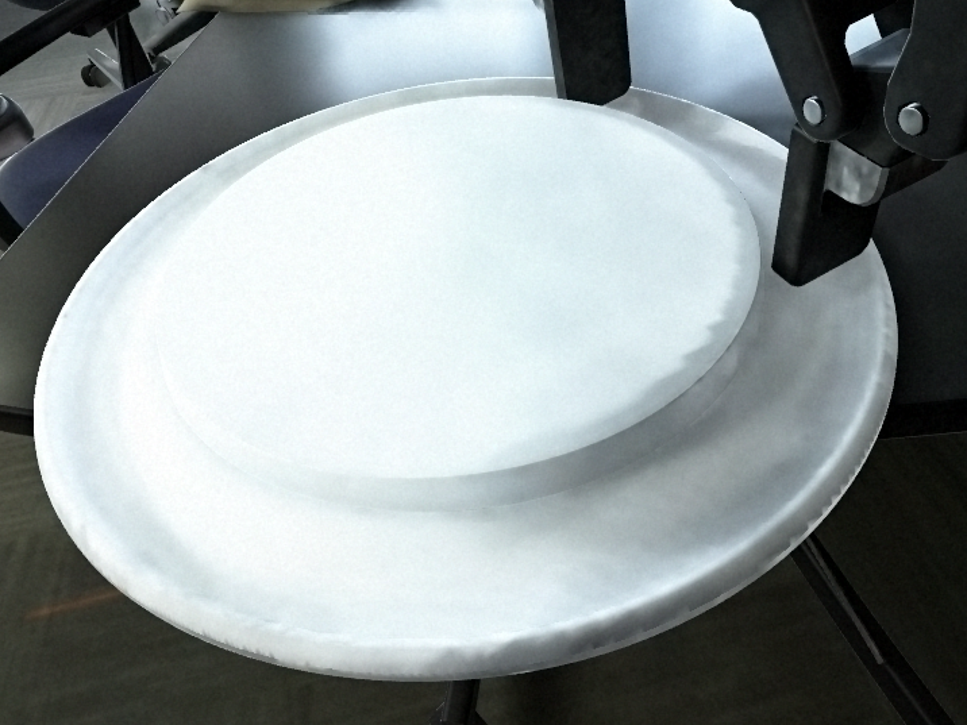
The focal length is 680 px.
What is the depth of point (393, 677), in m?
0.10
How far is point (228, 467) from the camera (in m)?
0.13
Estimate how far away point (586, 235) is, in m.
0.15
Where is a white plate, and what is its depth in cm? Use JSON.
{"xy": [511, 398], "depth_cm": 12.3}
